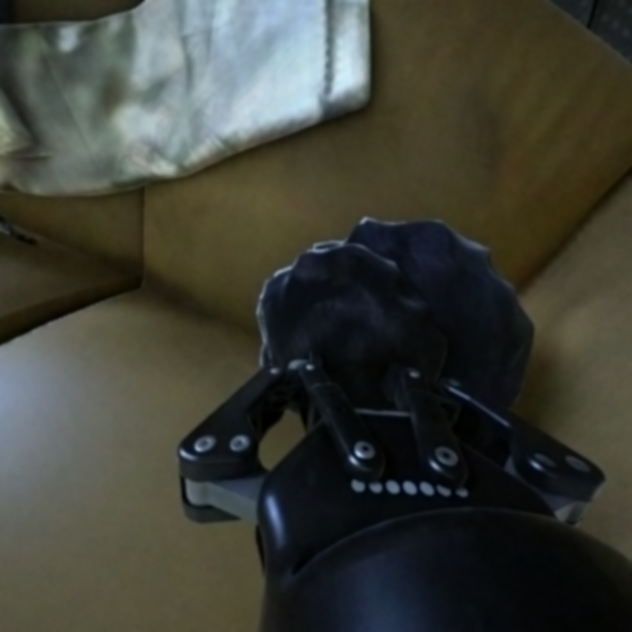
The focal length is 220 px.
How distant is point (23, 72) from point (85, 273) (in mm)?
227

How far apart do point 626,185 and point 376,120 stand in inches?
12.68

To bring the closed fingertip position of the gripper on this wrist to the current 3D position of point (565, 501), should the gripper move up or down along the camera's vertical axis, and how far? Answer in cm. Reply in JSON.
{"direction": "down", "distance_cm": 3.0}

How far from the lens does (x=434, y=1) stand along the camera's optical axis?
0.214 metres

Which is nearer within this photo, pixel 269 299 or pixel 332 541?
pixel 332 541

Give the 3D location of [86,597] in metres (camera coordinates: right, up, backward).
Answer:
(-0.151, -0.186, -0.148)

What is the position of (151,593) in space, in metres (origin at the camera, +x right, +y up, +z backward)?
(-0.115, -0.195, -0.158)

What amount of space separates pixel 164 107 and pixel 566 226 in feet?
1.699

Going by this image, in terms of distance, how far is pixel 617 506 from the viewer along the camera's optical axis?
0.187 metres

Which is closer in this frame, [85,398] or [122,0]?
[85,398]

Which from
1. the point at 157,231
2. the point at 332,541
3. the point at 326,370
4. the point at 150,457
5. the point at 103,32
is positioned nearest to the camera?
the point at 332,541

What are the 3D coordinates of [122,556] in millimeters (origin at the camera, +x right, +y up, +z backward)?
(-140, -174, -163)

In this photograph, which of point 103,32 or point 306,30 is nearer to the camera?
point 306,30

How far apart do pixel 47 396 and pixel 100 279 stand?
0.219 m

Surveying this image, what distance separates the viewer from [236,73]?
0.229 meters

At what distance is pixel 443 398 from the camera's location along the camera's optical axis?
4.53 inches

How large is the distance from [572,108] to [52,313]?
0.651 meters

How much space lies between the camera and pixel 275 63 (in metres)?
0.218

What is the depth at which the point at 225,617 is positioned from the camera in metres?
0.163

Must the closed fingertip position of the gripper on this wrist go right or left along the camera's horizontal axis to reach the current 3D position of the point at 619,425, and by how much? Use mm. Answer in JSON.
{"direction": "right", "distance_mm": 252}

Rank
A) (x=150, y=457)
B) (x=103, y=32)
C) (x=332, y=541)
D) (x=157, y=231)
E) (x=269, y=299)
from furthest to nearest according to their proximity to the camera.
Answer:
(x=157, y=231) → (x=103, y=32) → (x=150, y=457) → (x=269, y=299) → (x=332, y=541)

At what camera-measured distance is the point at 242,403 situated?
0.088 metres

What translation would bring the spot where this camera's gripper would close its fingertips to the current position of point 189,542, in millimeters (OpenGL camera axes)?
(-124, -150, -8)

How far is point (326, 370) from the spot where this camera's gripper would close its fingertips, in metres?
0.030

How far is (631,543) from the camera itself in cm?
17.5

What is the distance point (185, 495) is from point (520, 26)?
0.441 metres

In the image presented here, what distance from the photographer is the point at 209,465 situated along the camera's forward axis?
0.064 meters
